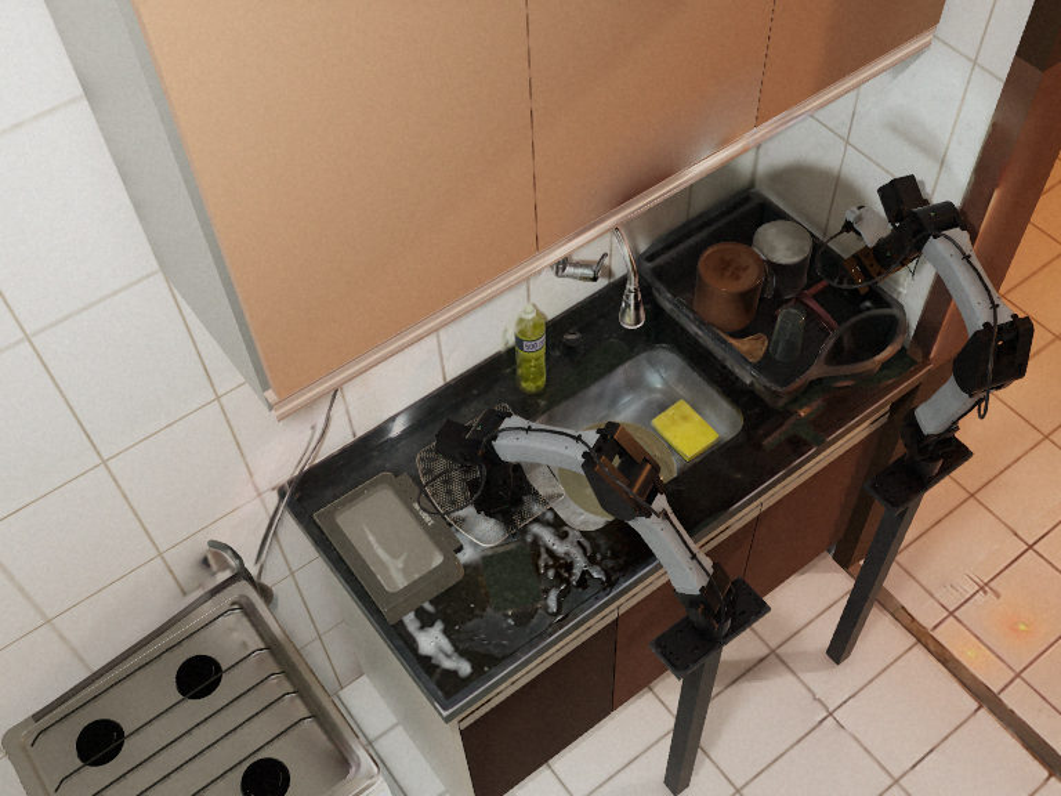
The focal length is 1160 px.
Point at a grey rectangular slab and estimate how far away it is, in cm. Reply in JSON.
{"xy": [391, 532], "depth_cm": 208.3}
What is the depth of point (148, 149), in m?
1.21
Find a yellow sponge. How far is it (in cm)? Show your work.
Position in the image: (679, 426)
Endpoints: (664, 410), (705, 451)
Apparent size = √((705 − 664)² + (451 − 410)²) = 58 px
Real size ≈ 12.2 cm
Depth = focal length × real size ÷ apparent size = 1160 × 12.2 ÷ 58 = 244.0 cm
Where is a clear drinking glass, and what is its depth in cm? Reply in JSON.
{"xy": [790, 337], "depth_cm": 222.4}
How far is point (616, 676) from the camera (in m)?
2.51
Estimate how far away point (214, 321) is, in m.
1.45
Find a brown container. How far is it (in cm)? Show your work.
Position in the image: (737, 278)
Endpoints: (696, 278), (759, 294)
Apparent size = √((759 − 696)² + (294 − 278)²) = 65 px
Real size ≈ 12.7 cm
Depth = focal length × real size ÷ apparent size = 1160 × 12.7 ÷ 65 = 226.6 cm
